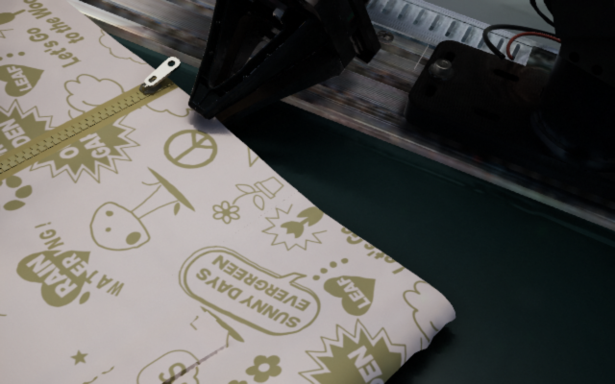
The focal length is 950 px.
Input: If I'm looking through this camera, how far away is pixel (405, 69)?
Output: 23 inches
Input: need distance pixel (370, 81) to pixel (231, 363)
Output: 9 inches
Input: Pick the nearer of pixel (370, 81) and pixel (44, 376).
Output: pixel (44, 376)
Input: Estimate the camera's range to pixel (231, 363).
Output: 16 inches
Input: What distance is pixel (319, 185) from the camera at?
Output: 20 inches
